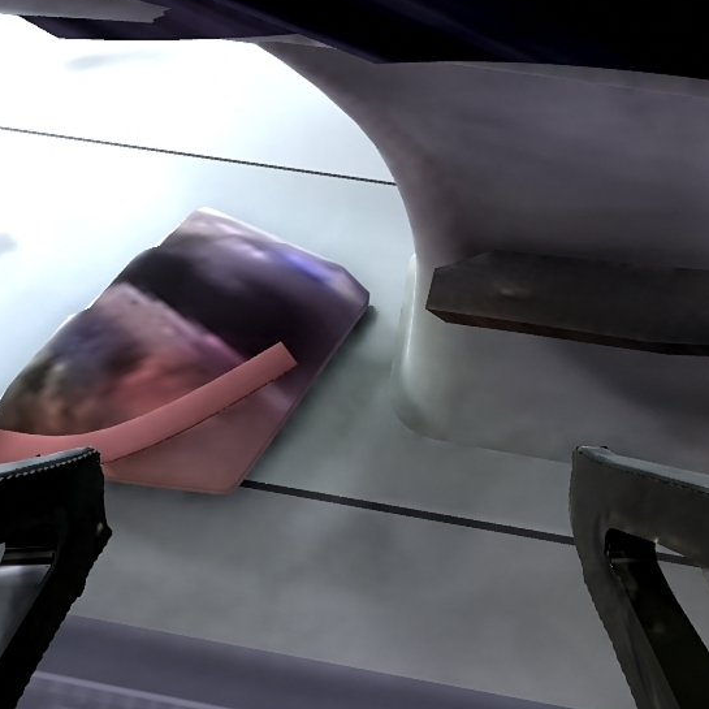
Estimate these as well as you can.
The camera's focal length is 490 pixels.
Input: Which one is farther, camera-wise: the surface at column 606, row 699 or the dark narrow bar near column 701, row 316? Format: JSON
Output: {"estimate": "surface at column 606, row 699"}
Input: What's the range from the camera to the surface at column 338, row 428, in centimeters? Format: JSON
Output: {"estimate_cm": 18.9}
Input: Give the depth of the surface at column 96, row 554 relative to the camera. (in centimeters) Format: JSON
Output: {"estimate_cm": 7.9}
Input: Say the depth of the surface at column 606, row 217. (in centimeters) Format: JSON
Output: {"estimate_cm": 9.8}
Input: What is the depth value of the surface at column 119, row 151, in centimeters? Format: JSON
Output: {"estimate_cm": 27.9}
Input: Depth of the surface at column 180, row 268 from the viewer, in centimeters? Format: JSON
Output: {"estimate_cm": 20.3}
